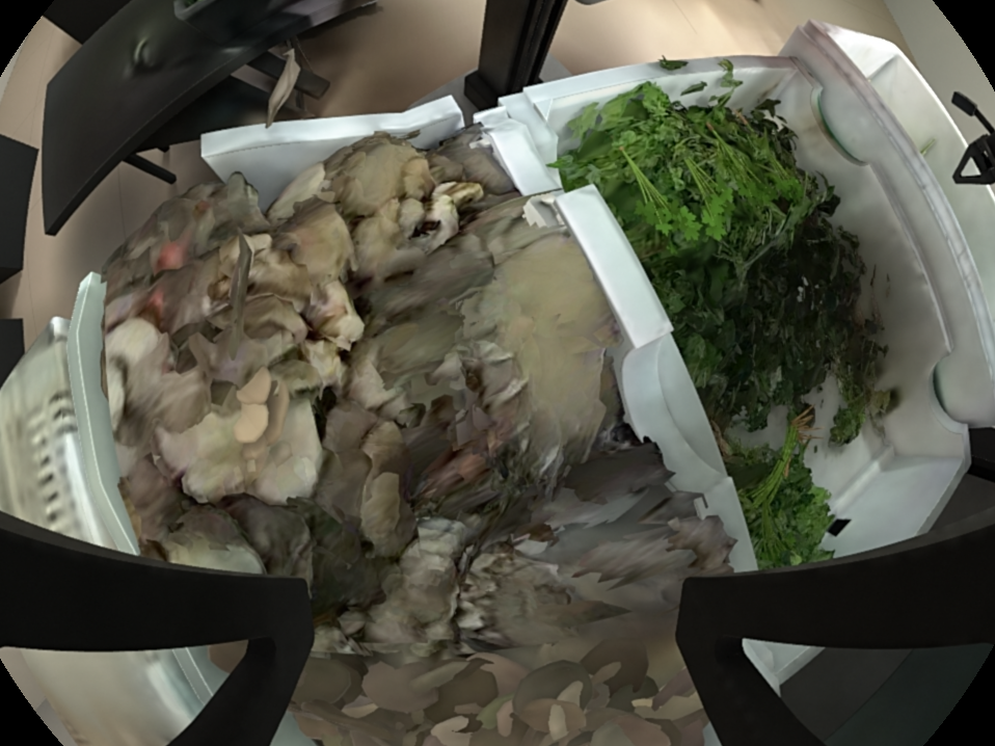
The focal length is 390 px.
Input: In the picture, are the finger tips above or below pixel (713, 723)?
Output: Above
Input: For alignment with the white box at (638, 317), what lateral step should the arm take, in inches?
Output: 3.0 in to the right
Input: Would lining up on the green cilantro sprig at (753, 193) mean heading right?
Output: Yes
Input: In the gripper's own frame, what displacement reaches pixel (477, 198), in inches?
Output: 0.5 in to the left; 7.4 in up; 7.2 in forward
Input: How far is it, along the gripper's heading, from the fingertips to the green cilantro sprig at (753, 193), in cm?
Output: 22.0 cm
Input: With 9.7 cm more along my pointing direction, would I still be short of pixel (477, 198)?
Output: Yes
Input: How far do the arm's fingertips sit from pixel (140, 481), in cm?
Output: 28.3 cm
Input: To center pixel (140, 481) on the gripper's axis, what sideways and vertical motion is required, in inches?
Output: 9.8 in to the left; 0.7 in down
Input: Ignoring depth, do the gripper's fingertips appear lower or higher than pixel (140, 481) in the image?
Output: Lower
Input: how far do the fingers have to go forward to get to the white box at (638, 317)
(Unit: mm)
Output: 129 mm
